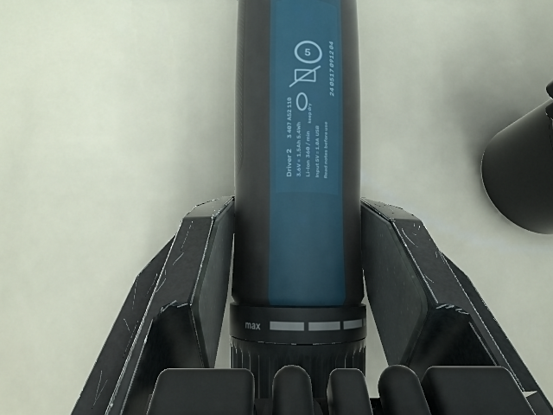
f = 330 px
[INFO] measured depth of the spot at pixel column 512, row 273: 128 mm.
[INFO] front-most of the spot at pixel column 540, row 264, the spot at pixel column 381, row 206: The spot at pixel column 381, row 206.
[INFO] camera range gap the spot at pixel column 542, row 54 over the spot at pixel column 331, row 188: 71 mm.
